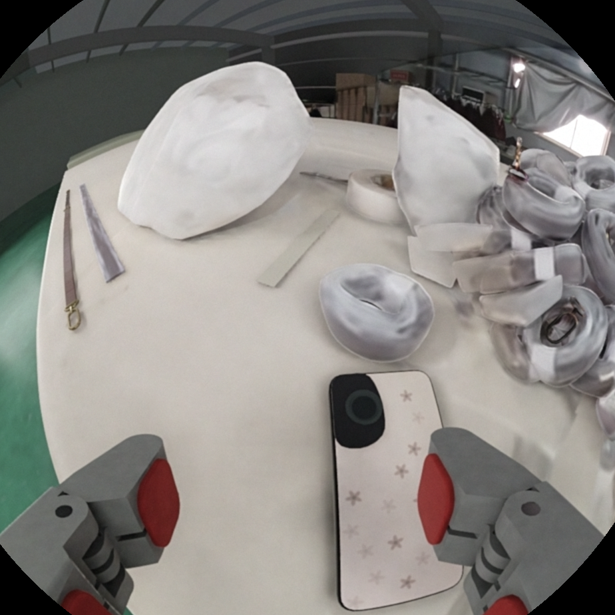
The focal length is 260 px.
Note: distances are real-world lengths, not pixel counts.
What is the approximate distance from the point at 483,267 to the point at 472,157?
0.425 feet

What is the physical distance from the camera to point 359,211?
1.195 ft

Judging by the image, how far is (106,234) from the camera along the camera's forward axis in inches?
13.78

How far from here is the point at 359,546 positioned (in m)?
0.096

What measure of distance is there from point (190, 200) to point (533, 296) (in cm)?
40.8

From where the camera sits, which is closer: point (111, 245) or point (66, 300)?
point (66, 300)

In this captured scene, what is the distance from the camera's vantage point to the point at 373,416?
15.0 centimetres

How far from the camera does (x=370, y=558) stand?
90 mm

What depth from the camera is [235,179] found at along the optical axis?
1.006ft

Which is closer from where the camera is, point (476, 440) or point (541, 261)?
point (476, 440)

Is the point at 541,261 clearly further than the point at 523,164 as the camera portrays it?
No

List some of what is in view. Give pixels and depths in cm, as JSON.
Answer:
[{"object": "packed grey strap coil", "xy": [402, 331], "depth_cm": 17.4}, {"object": "large white bag", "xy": [229, 133], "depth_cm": 32.3}, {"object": "brown strap", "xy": [70, 291], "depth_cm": 24.3}, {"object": "flat strip", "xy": [286, 261], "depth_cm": 27.8}]

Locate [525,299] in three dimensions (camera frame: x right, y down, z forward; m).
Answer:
(0.186, -0.008, 0.169)

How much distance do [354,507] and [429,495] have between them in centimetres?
6.3

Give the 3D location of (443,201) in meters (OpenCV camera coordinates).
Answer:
(0.161, -0.125, 0.262)

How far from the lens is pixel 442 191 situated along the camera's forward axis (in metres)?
0.254

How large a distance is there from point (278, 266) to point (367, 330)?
0.134 m

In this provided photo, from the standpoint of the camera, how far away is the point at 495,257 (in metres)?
0.191
